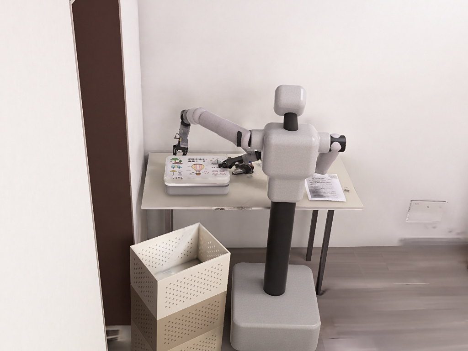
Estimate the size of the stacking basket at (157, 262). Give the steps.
Real size ~ 50.0 cm
Edge pixels: (133, 287), (225, 248)
Size in pixels = sqrt((225 - 133)**2 + (287 - 248)**2) = 100 px
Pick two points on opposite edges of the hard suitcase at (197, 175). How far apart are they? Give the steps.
Real size ~ 35.9 cm
Edge pixels: (164, 175), (229, 175)
Size in pixels = 229 - 164 = 65 px
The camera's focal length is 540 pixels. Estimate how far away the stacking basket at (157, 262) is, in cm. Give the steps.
Depth = focal length * real size / size in pixels = 540 * 50.0 / 100 = 270.0 cm
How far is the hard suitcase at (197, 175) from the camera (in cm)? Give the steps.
Depth = focal length * real size / size in pixels = 540 * 35.9 / 65 = 298.2 cm
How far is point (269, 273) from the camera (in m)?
2.987
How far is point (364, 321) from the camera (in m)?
3.272
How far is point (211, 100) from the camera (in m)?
3.247
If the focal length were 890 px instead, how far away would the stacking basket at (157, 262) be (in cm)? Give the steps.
Depth = focal length * real size / size in pixels = 890 * 50.0 / 100 = 445.0 cm
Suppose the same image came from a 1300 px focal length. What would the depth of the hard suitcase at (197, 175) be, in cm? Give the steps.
Depth = focal length * real size / size in pixels = 1300 * 35.9 / 65 = 718.0 cm
